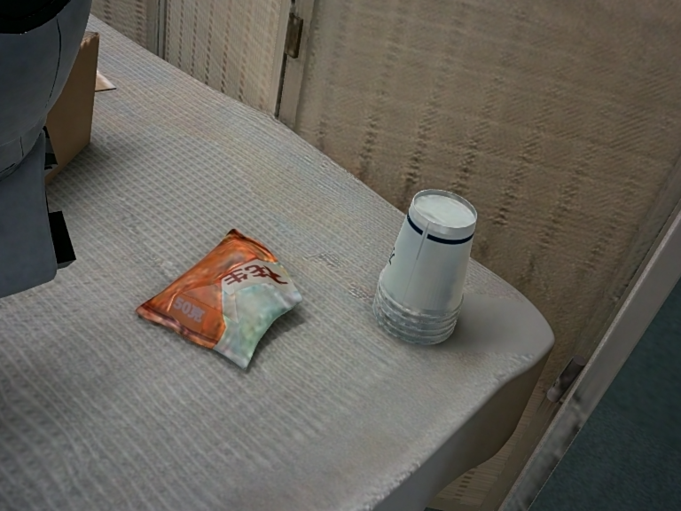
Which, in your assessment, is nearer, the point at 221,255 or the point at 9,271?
the point at 9,271

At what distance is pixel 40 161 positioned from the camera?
0.953 feet

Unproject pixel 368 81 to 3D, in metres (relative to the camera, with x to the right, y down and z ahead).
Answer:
(0.032, -0.199, 0.766)

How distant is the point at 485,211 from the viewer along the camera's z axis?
0.854 m

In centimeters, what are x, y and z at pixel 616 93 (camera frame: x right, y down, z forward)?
(30.8, -18.0, 74.6)

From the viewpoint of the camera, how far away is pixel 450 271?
523 mm

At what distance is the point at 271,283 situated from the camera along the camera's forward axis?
54.1 cm

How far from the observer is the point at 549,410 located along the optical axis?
3.438ft

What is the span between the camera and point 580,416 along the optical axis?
16.88 inches

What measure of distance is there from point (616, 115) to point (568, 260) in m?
0.207

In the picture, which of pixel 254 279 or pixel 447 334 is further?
pixel 447 334

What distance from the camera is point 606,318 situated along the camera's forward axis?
92.7 cm

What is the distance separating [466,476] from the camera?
46.33 inches

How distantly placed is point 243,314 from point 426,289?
14.5 cm

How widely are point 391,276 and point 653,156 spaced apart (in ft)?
1.394

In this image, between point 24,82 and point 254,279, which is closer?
point 24,82

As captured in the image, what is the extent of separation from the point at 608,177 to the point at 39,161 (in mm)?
691

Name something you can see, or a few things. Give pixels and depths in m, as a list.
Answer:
- orange snack bag (225, 321): 0.512 m
